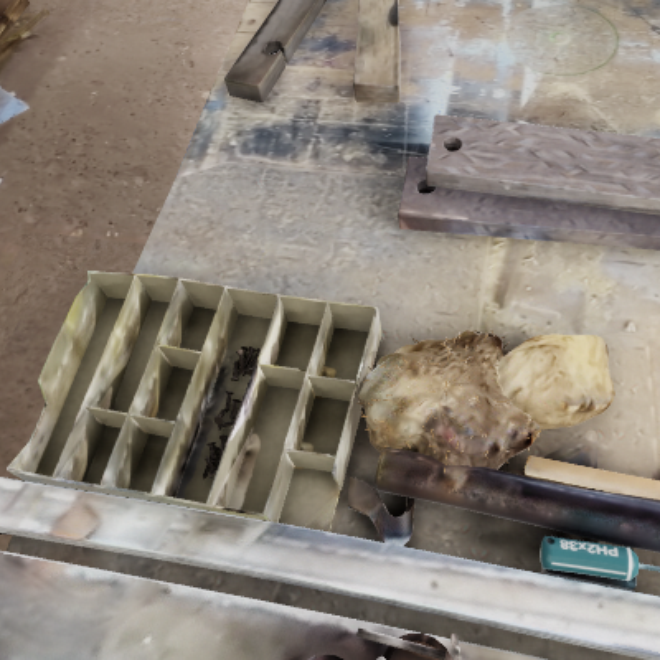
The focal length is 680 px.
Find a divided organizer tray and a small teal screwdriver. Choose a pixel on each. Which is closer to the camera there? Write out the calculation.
Divided organizer tray: pixel (162, 381), depth ≈ 52.7 cm
Small teal screwdriver: pixel (555, 553), depth ≈ 41.4 cm
Comparison: 41.4 < 52.7
Closer to the camera: small teal screwdriver
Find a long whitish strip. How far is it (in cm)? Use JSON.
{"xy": [213, 540], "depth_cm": 44.5}
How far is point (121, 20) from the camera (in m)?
1.953
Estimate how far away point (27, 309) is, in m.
1.481
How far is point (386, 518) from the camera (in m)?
0.457
